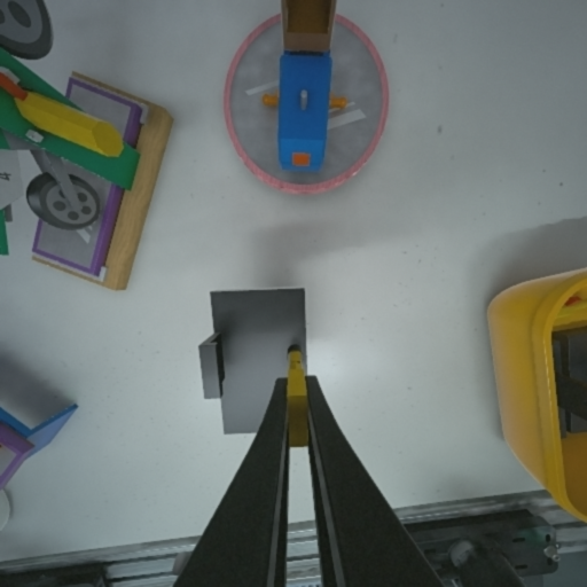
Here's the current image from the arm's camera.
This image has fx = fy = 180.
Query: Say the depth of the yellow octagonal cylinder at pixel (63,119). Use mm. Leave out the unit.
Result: 110
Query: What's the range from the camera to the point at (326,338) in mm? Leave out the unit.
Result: 224
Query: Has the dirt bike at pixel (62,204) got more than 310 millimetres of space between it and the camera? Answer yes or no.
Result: No.
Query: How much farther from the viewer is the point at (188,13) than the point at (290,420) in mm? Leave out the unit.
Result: 115
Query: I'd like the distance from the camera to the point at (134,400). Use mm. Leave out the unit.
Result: 238
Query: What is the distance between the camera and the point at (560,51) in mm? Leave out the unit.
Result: 186
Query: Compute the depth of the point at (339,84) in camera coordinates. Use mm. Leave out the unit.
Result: 171
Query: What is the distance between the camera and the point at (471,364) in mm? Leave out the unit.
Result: 224
